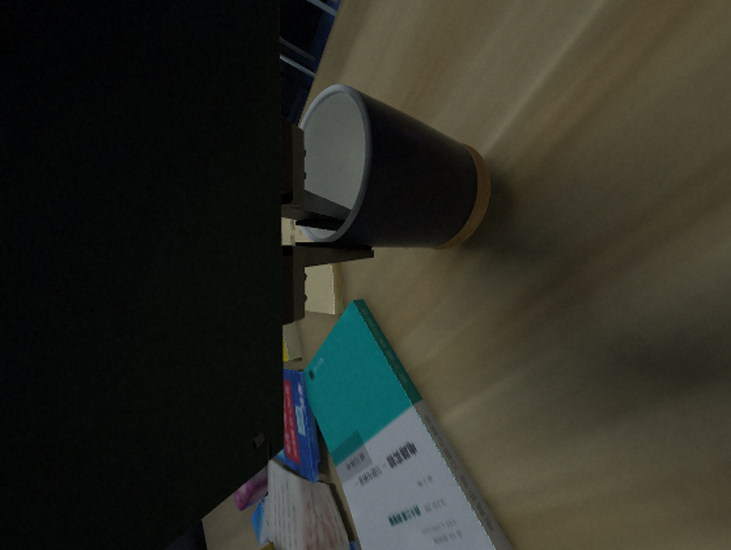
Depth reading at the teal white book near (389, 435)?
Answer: 12.0 inches.
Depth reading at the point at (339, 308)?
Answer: 14.9 inches.
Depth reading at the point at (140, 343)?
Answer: 2.4 inches.
